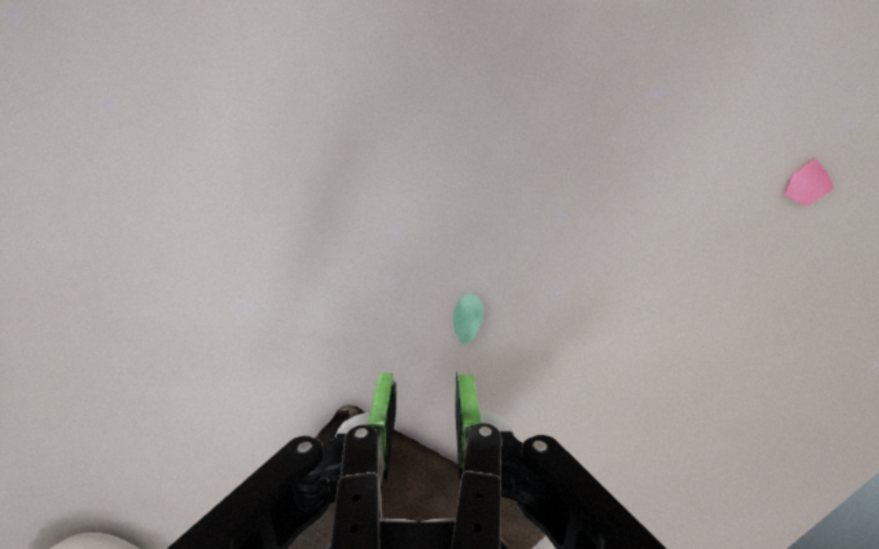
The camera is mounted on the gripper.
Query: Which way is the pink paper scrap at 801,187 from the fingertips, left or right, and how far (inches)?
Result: Right by 7 inches
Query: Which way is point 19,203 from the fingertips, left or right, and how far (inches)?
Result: Left by 8 inches
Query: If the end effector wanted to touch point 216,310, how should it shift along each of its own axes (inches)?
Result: Left by 5 inches, up by 1 inch, forward by 1 inch
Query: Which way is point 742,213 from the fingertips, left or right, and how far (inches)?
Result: Right by 6 inches
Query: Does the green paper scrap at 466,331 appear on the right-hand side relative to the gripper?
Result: Yes
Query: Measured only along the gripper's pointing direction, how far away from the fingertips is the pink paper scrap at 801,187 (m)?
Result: 0.03 metres
